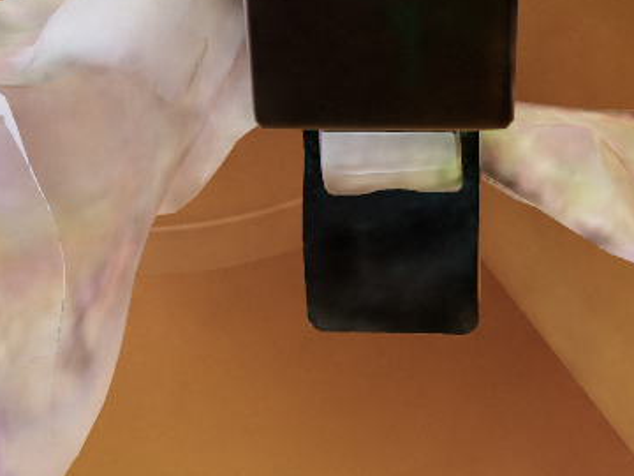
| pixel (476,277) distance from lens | 282 mm. |
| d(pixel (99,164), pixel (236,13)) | 26 mm. |
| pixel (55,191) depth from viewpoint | 246 mm. |
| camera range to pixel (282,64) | 233 mm. |
